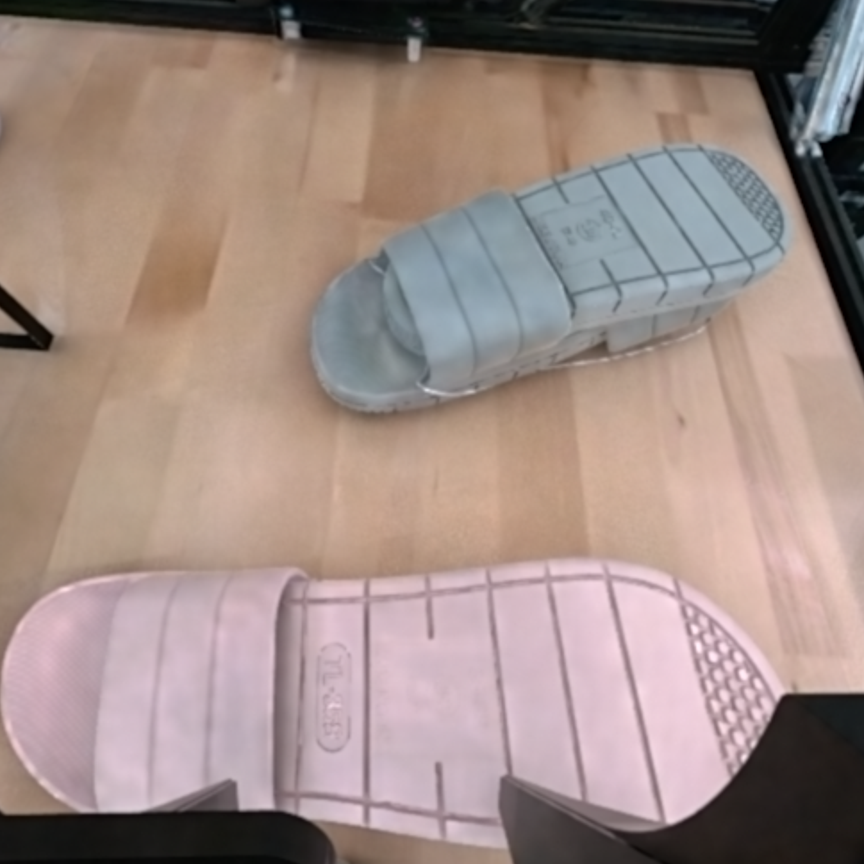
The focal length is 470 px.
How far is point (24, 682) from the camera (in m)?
0.200
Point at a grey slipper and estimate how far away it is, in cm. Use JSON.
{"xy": [468, 291], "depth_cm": 24.0}
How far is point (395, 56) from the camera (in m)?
0.405
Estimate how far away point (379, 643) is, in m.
0.179
